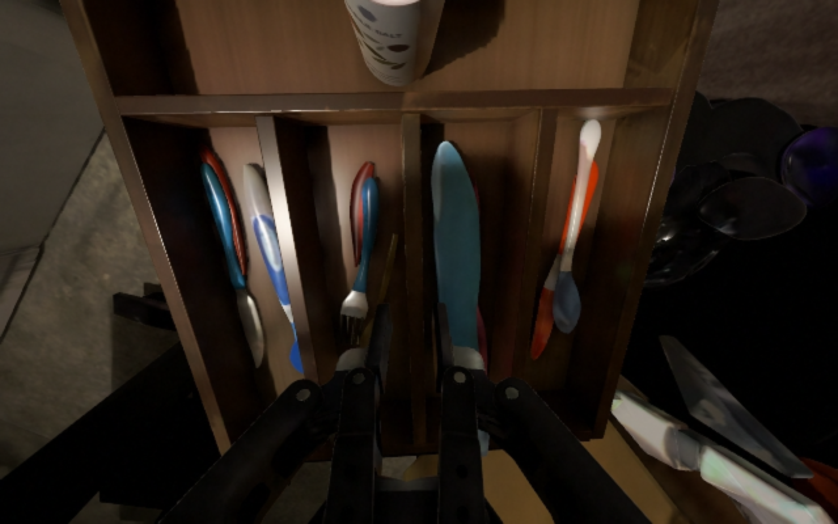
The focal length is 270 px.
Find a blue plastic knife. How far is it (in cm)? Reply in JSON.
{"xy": [458, 224], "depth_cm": 17.7}
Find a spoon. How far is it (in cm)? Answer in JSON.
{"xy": [570, 312], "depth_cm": 20.0}
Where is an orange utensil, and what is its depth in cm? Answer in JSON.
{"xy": [542, 330], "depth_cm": 20.7}
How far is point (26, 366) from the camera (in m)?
0.98
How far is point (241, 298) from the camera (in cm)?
20.0
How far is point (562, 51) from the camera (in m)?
0.16
